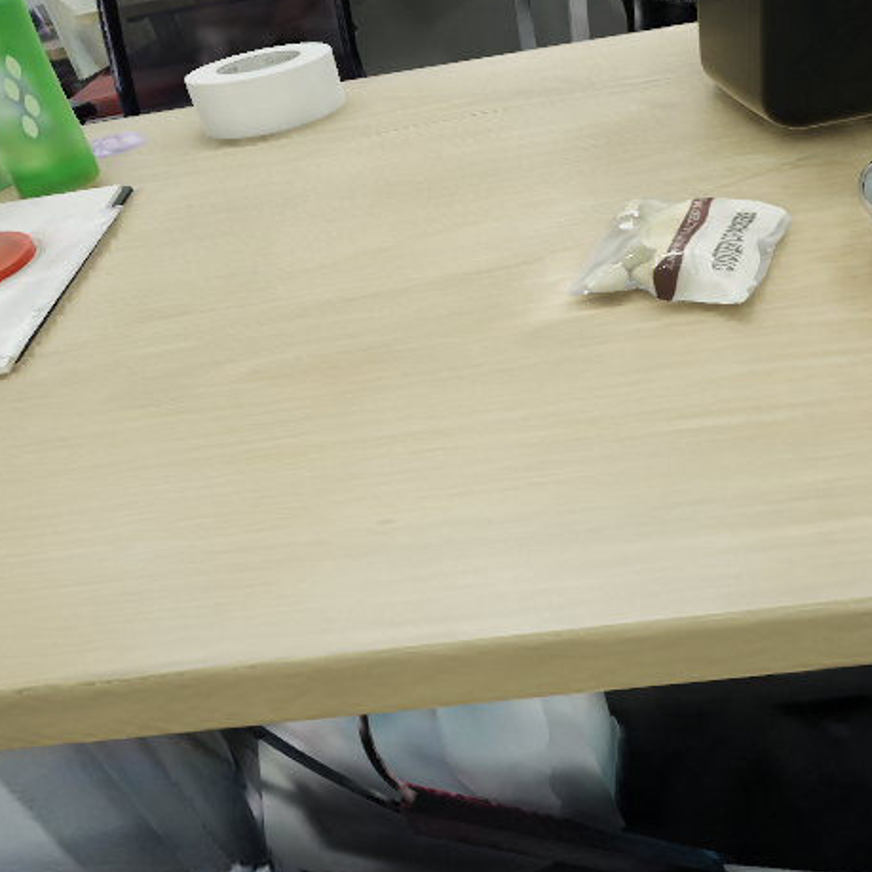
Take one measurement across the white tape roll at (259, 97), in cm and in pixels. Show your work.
Real size ≈ 13.0 cm
Edges: (195, 109), (338, 73)
Size in the image = √((338 - 195)² + (109 - 73)²) = 147 px
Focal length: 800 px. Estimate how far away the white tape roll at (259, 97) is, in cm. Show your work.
Depth = focal length · real size / size in the image = 800 · 13.0 / 147 = 70.7 cm
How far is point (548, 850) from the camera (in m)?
0.61
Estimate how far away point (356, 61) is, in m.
1.83
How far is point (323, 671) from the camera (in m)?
0.23
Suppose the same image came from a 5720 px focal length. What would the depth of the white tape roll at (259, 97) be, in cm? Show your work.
Depth = focal length · real size / size in the image = 5720 · 13.0 / 147 = 505.9 cm
